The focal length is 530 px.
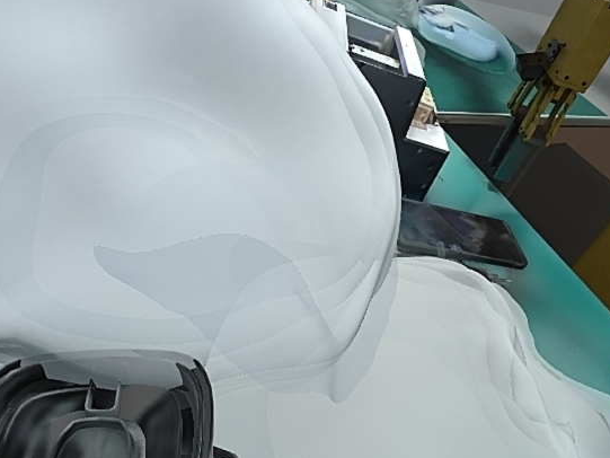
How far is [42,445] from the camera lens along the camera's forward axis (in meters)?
0.282

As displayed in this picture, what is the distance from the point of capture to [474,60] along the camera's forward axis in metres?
1.025

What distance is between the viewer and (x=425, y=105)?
1.882 ft

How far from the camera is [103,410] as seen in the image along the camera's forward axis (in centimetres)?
28.6

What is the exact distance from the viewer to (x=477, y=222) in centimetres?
60.5

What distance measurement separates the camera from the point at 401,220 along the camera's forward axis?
21.99 inches

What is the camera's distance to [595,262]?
3.107 ft

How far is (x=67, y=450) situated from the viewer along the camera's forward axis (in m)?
0.280

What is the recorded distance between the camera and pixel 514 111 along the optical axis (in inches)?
25.42
